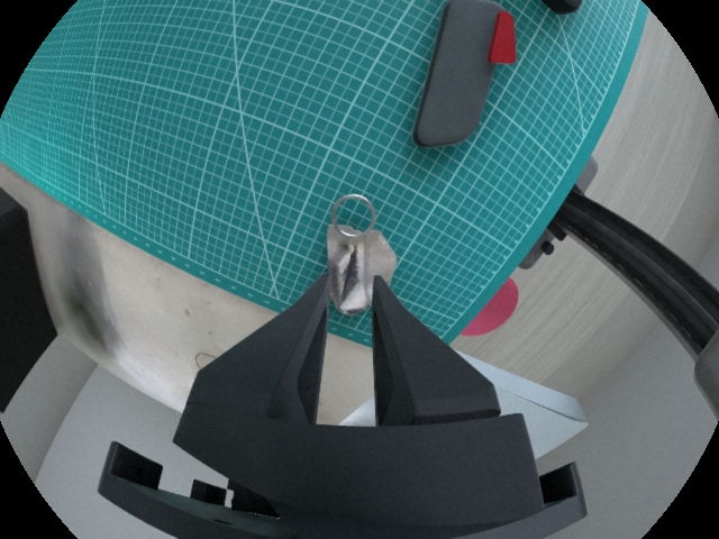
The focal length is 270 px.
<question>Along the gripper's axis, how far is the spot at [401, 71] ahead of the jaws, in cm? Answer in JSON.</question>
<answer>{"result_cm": 2.1}</answer>
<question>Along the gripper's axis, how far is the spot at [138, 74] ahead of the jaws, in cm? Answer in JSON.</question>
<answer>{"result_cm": 2.2}</answer>
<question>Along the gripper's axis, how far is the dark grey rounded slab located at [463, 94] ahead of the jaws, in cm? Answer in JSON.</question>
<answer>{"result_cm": 1.0}</answer>
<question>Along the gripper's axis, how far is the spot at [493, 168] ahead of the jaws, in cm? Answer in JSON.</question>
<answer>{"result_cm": 1.7}</answer>
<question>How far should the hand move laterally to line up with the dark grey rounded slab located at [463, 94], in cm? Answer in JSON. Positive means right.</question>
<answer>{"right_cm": 4.1}</answer>
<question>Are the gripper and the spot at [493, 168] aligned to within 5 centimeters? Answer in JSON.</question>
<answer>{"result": false}</answer>
